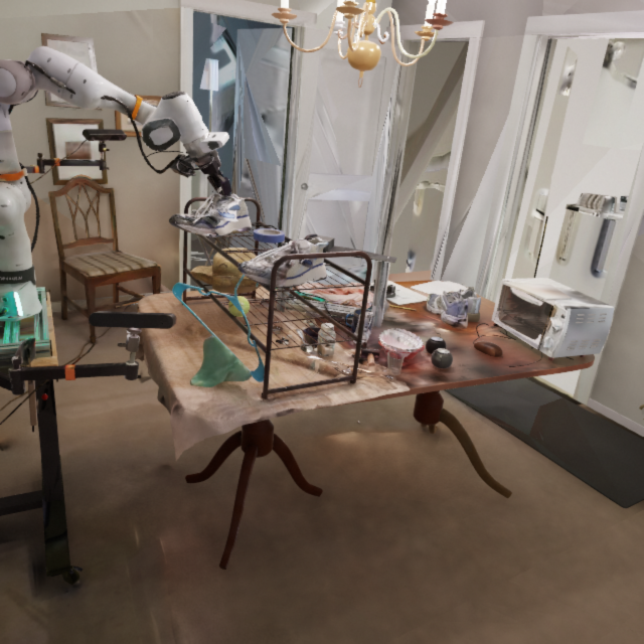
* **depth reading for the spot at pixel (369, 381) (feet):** 5.6
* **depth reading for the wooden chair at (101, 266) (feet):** 11.4
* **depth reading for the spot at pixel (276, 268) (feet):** 4.7
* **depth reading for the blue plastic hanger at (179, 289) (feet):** 5.6
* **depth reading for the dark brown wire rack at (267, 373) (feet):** 5.1
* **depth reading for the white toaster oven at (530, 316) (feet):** 6.8
